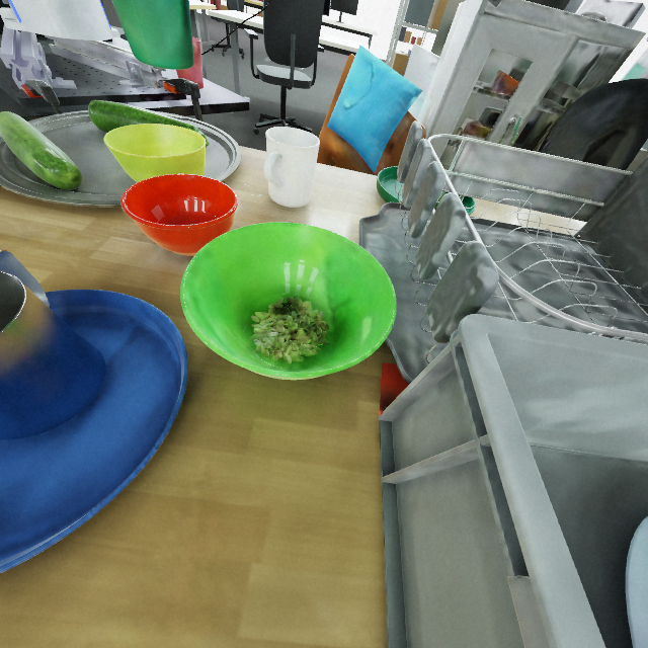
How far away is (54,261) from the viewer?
253 mm

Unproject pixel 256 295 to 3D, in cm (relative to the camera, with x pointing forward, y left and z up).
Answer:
(25.3, 6.8, 2.9)

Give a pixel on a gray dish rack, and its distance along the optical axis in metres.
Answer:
(547, 173), 0.346 metres

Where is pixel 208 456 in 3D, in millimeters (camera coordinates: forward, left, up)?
(173, 80, -91)

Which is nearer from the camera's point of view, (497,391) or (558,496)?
(497,391)

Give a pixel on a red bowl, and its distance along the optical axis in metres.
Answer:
(168, 213), 0.300 metres

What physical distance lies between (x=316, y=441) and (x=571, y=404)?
0.538ft

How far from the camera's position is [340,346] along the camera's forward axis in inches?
9.07

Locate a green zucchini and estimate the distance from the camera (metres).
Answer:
[47,167], 0.292 metres

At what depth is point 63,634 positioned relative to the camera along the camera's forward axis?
120mm

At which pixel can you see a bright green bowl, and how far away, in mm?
[338, 270], 253 mm

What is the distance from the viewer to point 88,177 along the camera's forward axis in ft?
1.136

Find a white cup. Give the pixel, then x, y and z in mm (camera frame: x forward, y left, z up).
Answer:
[284, 164], at (336, 53, 213)

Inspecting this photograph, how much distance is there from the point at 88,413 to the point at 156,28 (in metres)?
0.333

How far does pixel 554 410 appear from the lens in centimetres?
16.0

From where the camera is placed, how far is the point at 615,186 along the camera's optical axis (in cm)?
35.1

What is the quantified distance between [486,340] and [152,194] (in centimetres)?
34.8

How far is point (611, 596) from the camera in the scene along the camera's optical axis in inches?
6.28

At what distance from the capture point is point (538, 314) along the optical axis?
280 mm

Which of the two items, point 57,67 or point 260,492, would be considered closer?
point 260,492

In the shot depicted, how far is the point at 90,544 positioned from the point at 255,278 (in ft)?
0.683
